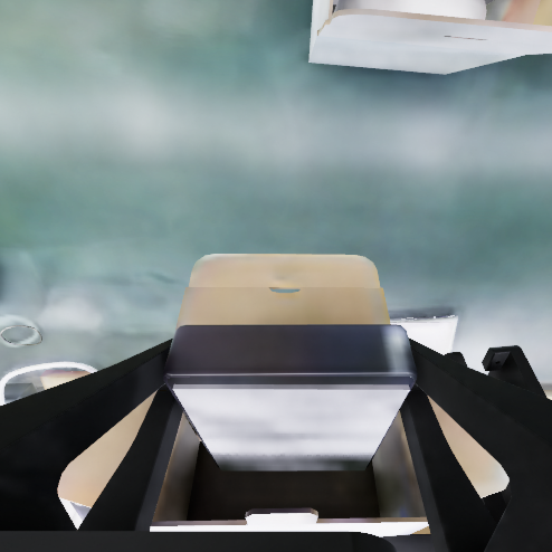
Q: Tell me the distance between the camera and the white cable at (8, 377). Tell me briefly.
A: The white cable at (8, 377) sits 311 mm from the camera.
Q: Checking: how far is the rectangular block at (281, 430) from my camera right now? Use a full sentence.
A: The z-distance from the camera to the rectangular block at (281, 430) is 114 mm.
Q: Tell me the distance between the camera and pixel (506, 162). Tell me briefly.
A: The distance between the lens and pixel (506, 162) is 282 mm.
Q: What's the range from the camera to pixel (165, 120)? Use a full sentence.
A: In this image, the depth of pixel (165, 120) is roughly 286 mm.
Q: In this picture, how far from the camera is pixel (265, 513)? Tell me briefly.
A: Looking through the camera, pixel (265, 513) is about 97 mm away.
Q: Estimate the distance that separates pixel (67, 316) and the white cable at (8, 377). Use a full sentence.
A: A string stretched from pixel (67, 316) to the white cable at (8, 377) would measure 78 mm.
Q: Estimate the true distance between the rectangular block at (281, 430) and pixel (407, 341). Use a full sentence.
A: The straight-line distance between the rectangular block at (281, 430) and pixel (407, 341) is 54 mm.
